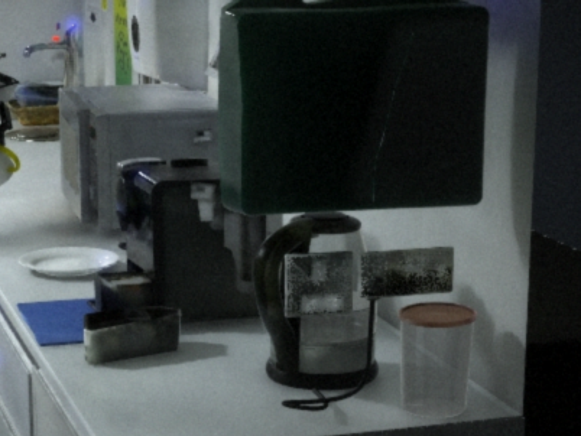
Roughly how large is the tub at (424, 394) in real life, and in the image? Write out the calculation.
Actual size ≈ 12.7 cm
Edge pixels: (435, 417), (437, 328)
Apparent size = √((437 - 435)² + (417 - 328)²) = 89 px
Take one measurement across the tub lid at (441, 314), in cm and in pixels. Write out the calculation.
Actual size ≈ 10.6 cm
Edge pixels: (397, 314), (476, 314)
Apparent size = 476 - 397 = 79 px
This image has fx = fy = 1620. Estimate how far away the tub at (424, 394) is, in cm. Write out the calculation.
Depth = focal length × actual size / apparent size = 1620 × 12.7 / 89 = 231.2 cm
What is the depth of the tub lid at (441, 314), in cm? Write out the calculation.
Depth = focal length × actual size / apparent size = 1620 × 10.6 / 79 = 217.4 cm
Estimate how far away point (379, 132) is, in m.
2.042
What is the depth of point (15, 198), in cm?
368.8
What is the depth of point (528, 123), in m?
2.121
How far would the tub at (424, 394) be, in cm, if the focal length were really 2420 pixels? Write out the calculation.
Depth = focal length × actual size / apparent size = 2420 × 12.7 / 89 = 345.3 cm
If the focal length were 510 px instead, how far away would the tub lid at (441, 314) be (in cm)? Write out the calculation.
Depth = focal length × actual size / apparent size = 510 × 10.6 / 79 = 68.4 cm
